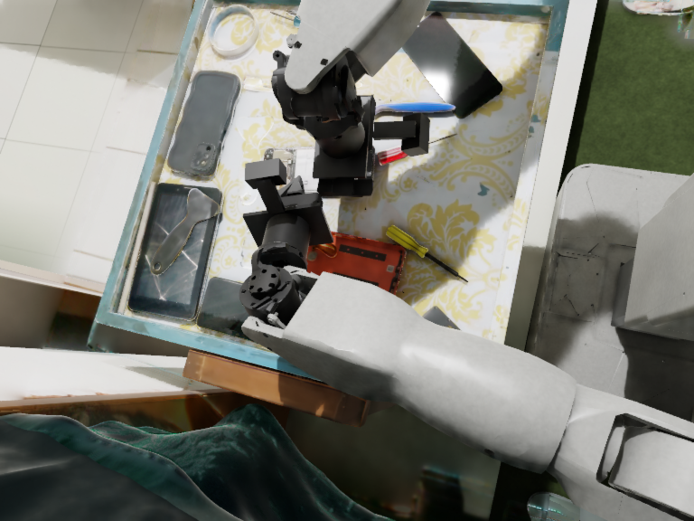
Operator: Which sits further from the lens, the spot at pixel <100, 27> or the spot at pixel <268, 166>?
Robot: spot at pixel <100, 27>
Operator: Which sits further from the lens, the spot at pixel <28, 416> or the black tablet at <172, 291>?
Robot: black tablet at <172, 291>
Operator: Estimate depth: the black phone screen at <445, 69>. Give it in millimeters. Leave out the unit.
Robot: 742
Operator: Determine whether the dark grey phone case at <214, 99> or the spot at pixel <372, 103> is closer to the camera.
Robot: spot at pixel <372, 103>
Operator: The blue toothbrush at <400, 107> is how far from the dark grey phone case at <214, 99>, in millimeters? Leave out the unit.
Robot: 292
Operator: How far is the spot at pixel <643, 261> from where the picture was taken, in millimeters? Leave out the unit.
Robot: 775
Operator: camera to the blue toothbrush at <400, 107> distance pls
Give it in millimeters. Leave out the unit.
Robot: 735
